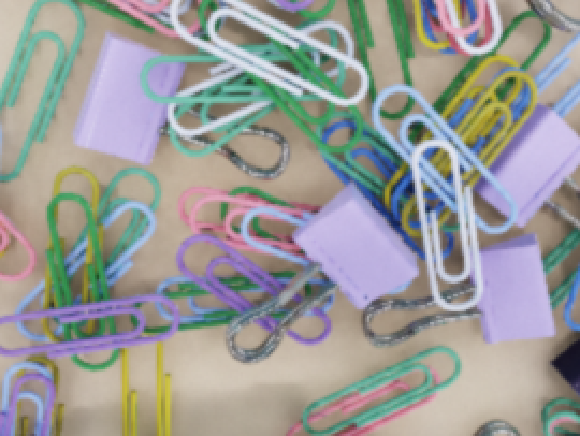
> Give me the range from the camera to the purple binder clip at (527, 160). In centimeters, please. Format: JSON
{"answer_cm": 12}
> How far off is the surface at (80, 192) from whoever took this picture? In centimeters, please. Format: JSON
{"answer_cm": 13}
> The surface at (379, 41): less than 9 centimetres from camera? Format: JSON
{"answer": false}
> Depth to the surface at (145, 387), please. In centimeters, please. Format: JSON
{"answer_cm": 14}
